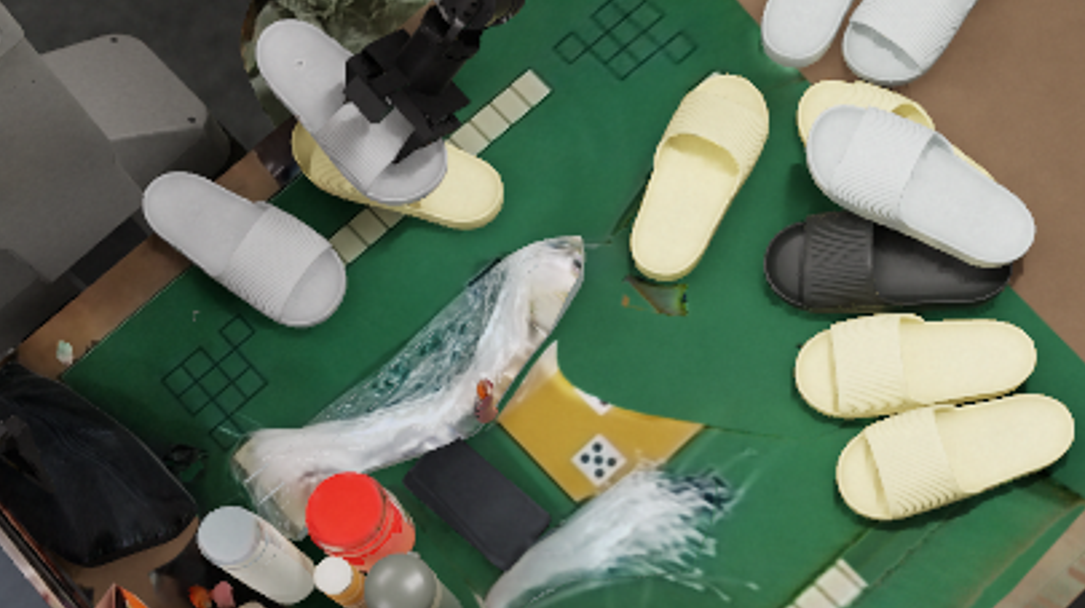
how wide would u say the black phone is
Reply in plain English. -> To grasp the black phone, the gripper must open about 8 centimetres.
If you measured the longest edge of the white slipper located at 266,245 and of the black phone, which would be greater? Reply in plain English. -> The bigger of the two, the white slipper located at 266,245 or the black phone, is the white slipper.
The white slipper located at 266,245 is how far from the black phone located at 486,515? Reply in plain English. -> The vector from the black phone located at 486,515 to the white slipper located at 266,245 has a length of 38 centimetres.
